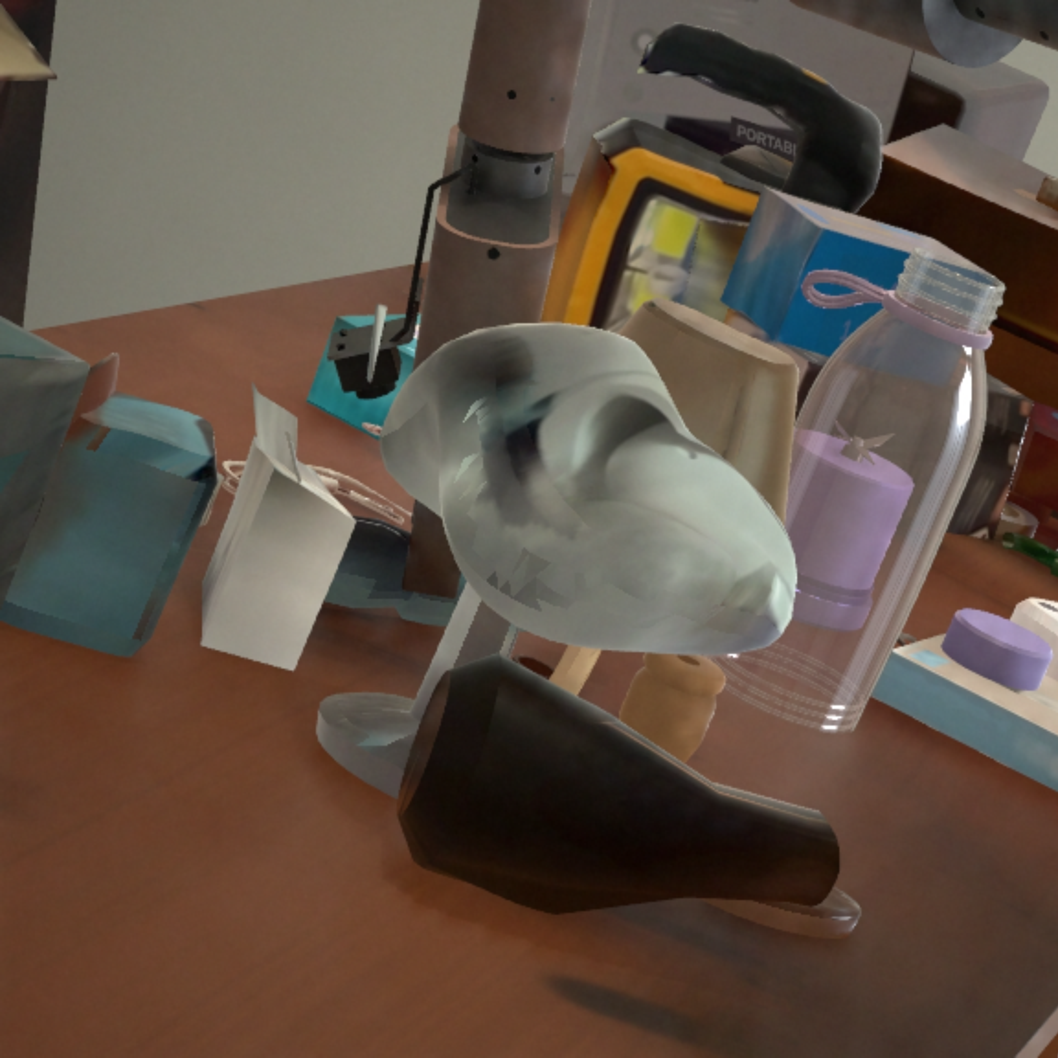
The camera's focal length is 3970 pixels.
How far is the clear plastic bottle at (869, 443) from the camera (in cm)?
173.9
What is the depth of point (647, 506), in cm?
141.6
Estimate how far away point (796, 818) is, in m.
1.395
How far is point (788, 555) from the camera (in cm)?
146.4
